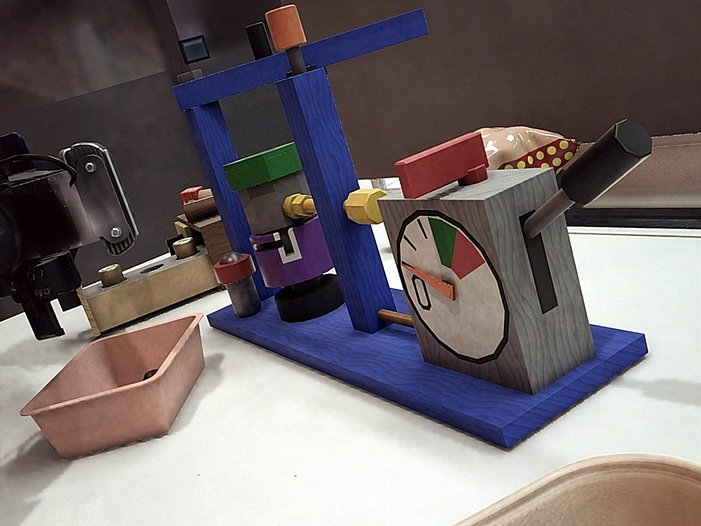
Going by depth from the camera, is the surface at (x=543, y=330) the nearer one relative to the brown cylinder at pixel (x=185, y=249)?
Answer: yes
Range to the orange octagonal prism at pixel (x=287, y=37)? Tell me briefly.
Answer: Estimated at 501 mm.
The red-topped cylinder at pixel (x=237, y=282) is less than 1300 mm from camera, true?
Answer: yes
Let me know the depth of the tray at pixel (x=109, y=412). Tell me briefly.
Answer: Depth: 514 mm.
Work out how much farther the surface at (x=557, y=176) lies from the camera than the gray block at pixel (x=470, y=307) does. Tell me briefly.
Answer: The surface at (x=557, y=176) is farther by 403 mm.
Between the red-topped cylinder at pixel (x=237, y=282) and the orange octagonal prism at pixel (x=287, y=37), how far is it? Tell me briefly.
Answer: About 246 mm.
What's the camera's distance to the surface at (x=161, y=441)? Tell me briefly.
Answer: Roughly 514 mm.
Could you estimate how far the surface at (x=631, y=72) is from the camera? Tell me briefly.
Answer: Looks like 739 mm.
